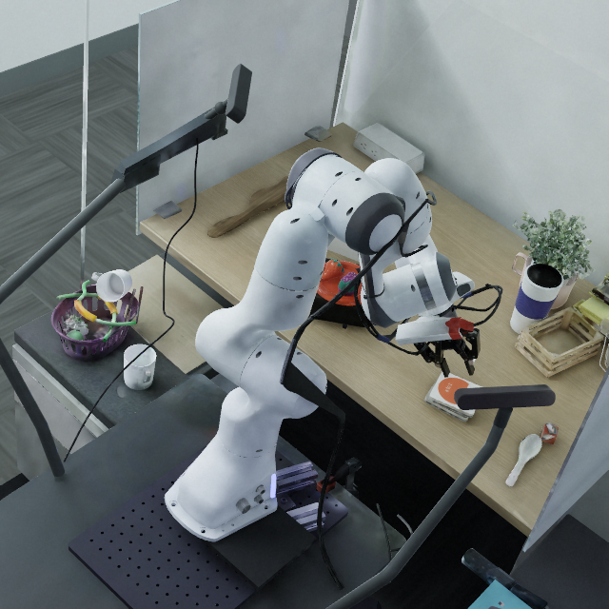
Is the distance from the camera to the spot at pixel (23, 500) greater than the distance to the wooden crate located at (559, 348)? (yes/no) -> no
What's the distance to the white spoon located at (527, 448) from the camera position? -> 2.35 meters
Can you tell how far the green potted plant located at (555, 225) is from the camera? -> 2.63 meters
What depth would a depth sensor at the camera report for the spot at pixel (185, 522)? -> 2.08 meters
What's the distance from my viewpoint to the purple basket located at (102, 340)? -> 2.60 meters
